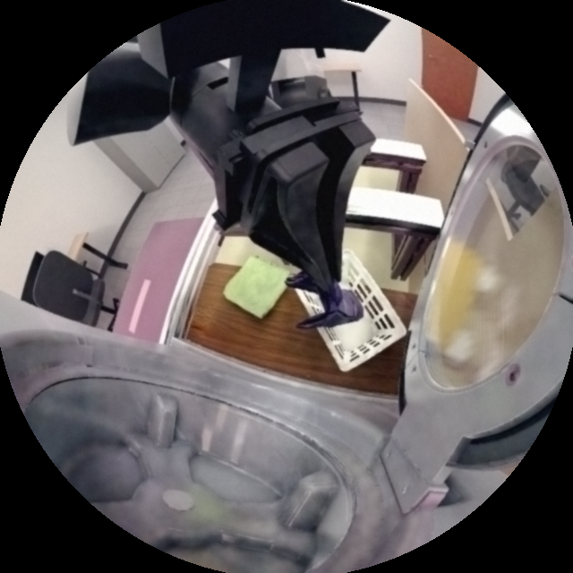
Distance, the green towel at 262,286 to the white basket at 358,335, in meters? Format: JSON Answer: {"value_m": 0.186}
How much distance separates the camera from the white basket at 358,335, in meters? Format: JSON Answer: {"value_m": 0.296}
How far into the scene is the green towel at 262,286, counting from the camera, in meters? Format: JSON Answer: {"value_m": 0.363}
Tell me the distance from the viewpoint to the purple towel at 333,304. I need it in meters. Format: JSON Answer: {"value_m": 0.169}
